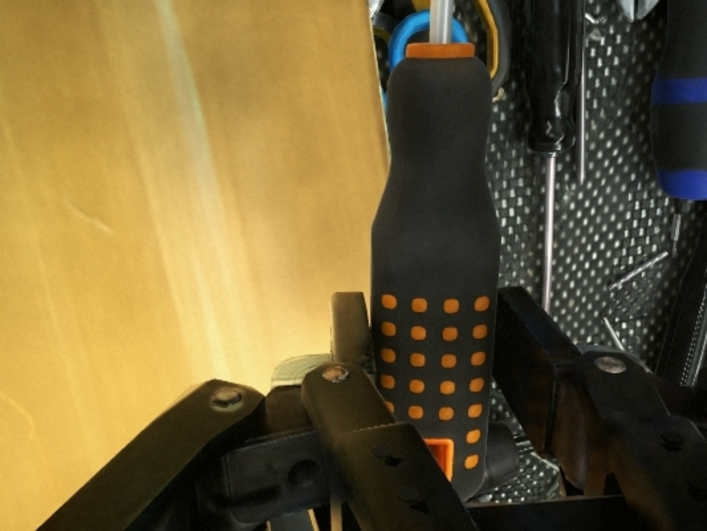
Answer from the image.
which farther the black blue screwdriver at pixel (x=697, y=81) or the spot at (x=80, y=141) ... the black blue screwdriver at pixel (x=697, y=81)
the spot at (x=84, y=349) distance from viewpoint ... 220 millimeters
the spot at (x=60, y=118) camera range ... 198 millimeters
